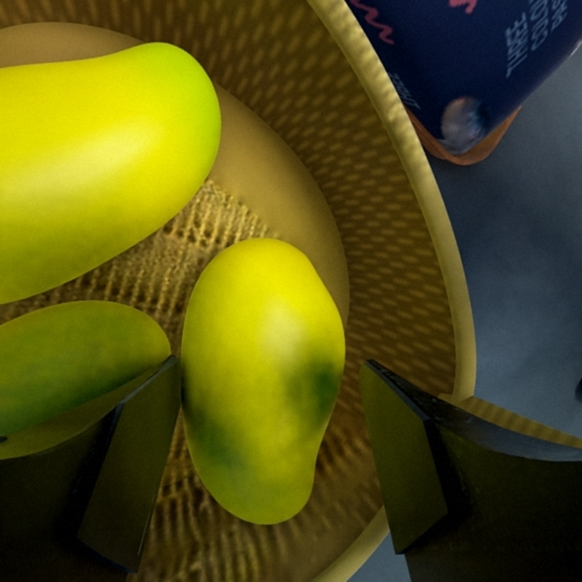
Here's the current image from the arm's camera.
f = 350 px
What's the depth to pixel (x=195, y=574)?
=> About 14.2 cm
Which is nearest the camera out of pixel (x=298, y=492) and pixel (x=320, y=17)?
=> Pixel (x=320, y=17)
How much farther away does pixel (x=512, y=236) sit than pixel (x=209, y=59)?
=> About 9.4 cm
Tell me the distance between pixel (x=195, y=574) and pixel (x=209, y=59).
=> About 21.2 cm
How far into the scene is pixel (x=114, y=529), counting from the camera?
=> About 8.5 cm
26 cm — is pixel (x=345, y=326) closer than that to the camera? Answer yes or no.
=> Yes
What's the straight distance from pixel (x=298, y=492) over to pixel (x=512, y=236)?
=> About 21.5 cm
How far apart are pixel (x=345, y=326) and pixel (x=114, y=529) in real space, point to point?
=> About 13.9 cm
